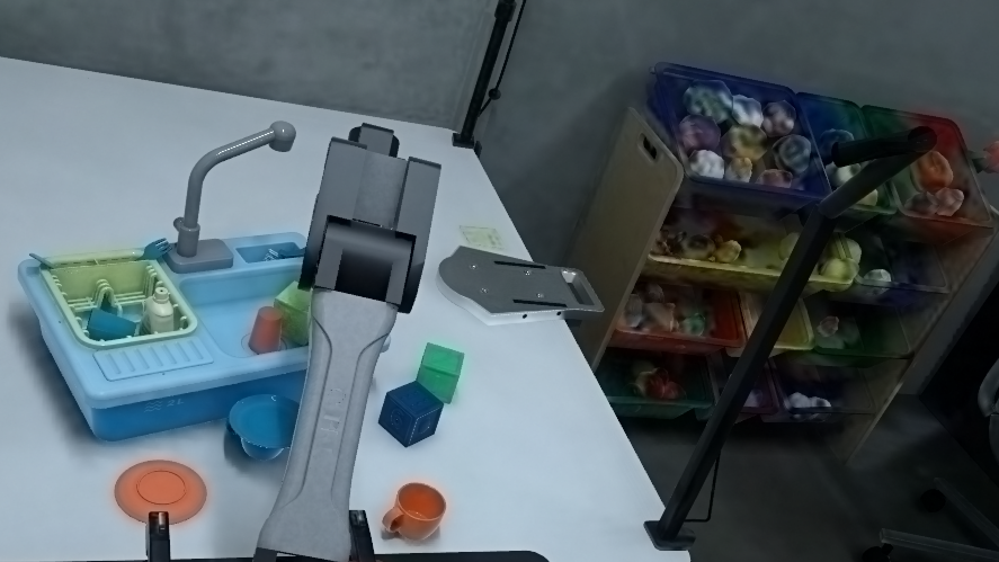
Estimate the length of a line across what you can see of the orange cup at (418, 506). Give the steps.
Physical size ≈ 6.6 cm
Edge pixels: (402, 536), (430, 486)
Size in the image = √((430 - 402)² + (536 - 486)²) = 57 px
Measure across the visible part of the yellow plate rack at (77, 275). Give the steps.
Physical size ≈ 14.0 cm
Edge pixels: (57, 306), (175, 289)
Size in the image = √((175 - 57)² + (306 - 289)²) = 119 px
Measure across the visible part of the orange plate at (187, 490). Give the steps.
Physical size ≈ 9.7 cm
Edge pixels: (114, 489), (207, 494)
Size in the image = √((207 - 114)² + (494 - 489)²) = 93 px
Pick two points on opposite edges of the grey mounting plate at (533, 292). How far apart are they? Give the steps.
Physical size ≈ 28.5 cm
Edge pixels: (436, 277), (603, 311)
Size in the image = √((603 - 436)² + (311 - 277)²) = 170 px
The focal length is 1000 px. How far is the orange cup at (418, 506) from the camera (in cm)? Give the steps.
Depth = focal length × physical size / size in the image = 1000 × 6.6 / 57 = 115.8 cm
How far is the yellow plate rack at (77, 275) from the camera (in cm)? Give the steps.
Depth = focal length × physical size / size in the image = 1000 × 14.0 / 119 = 117.6 cm
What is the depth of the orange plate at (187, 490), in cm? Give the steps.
Depth = focal length × physical size / size in the image = 1000 × 9.7 / 93 = 104.3 cm
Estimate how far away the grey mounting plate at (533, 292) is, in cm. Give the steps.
Depth = focal length × physical size / size in the image = 1000 × 28.5 / 170 = 167.6 cm
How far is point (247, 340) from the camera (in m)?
1.300
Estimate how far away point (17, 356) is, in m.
1.208
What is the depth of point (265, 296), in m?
1.368
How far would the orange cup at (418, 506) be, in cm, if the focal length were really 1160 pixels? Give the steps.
Depth = focal length × physical size / size in the image = 1160 × 6.6 / 57 = 134.3 cm
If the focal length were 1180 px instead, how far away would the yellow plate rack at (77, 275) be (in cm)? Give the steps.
Depth = focal length × physical size / size in the image = 1180 × 14.0 / 119 = 138.8 cm
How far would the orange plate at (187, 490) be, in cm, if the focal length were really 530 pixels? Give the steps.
Depth = focal length × physical size / size in the image = 530 × 9.7 / 93 = 55.3 cm
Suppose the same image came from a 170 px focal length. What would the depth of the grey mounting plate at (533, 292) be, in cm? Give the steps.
Depth = focal length × physical size / size in the image = 170 × 28.5 / 170 = 28.5 cm
